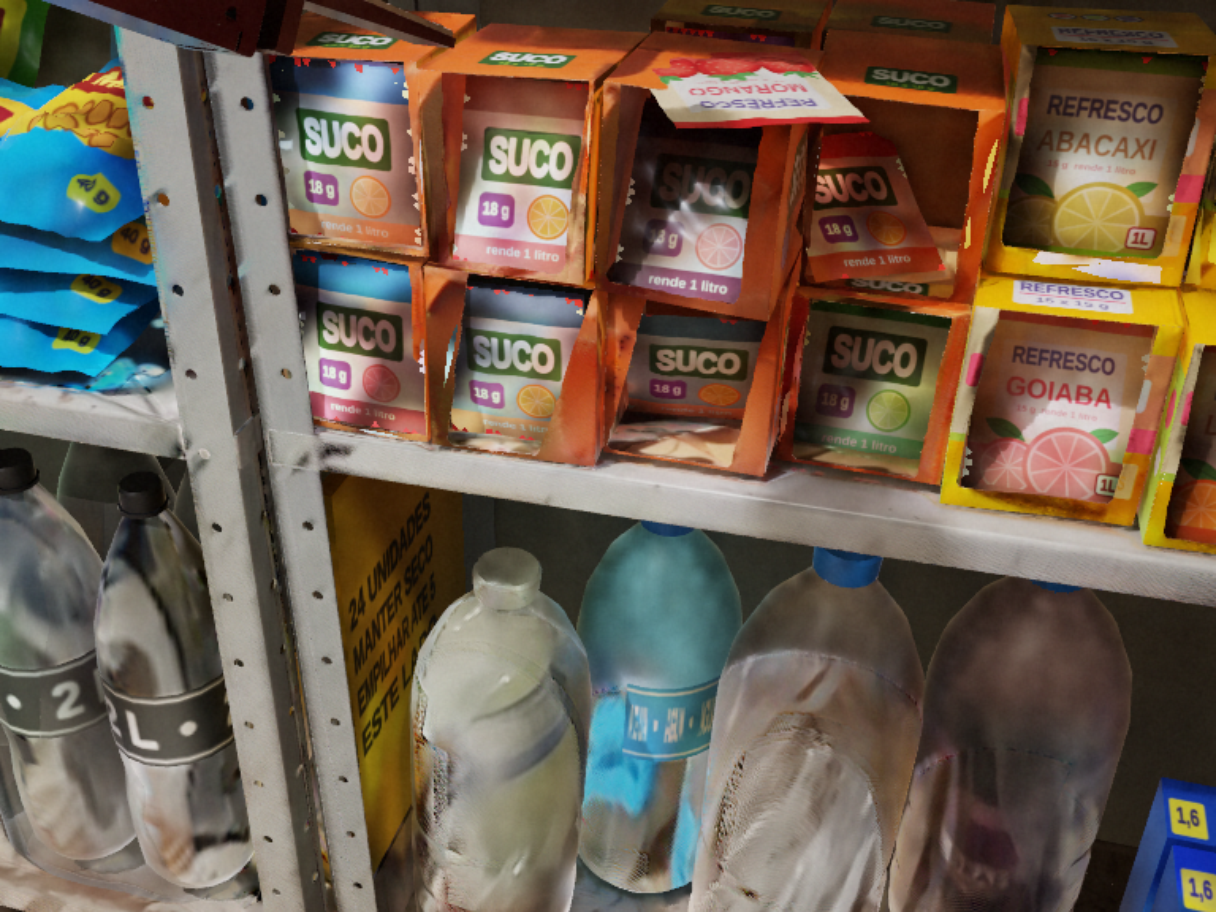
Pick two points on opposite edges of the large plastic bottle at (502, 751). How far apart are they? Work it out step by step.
Physical size ≈ 12.1 cm
Edge pixels: (410, 751), (587, 751)
Size in the image = 587 - 410 = 177 px
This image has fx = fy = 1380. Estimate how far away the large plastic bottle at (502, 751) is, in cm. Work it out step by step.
Depth = focal length * physical size / size in the image = 1380 * 12.1 / 177 = 94.3 cm
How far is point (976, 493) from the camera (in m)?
0.715
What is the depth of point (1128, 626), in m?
1.067
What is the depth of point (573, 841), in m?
1.014
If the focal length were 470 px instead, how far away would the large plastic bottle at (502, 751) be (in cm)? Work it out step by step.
Depth = focal length * physical size / size in the image = 470 * 12.1 / 177 = 32.1 cm
